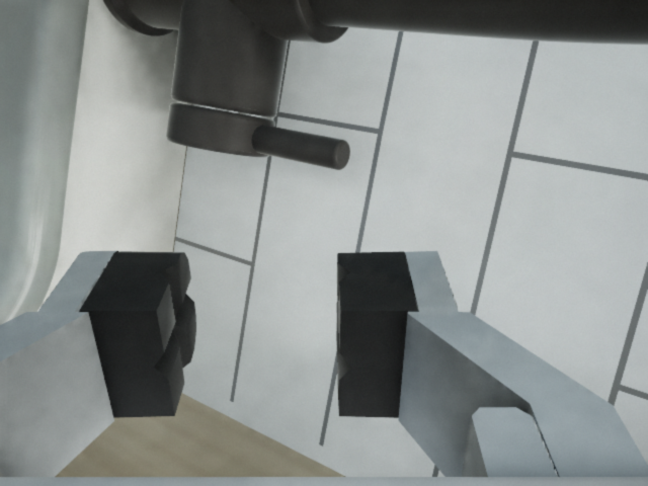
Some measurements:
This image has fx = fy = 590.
farthest of the spot at pixel (81, 407) and the tap lever @ (262, 132)	the tap lever @ (262, 132)
shallower of the spot at pixel (128, 388) and the spot at pixel (463, 137)	the spot at pixel (128, 388)
the spot at pixel (24, 355) z distance from camera	0.064 m
the spot at pixel (48, 196) depth estimate	0.159 m
the spot at pixel (537, 129) range from camera	0.146 m
Euclidean distance the spot at pixel (48, 196) to the tap lever @ (262, 132)	0.061 m
the spot at pixel (65, 129) distance to camera	0.159 m
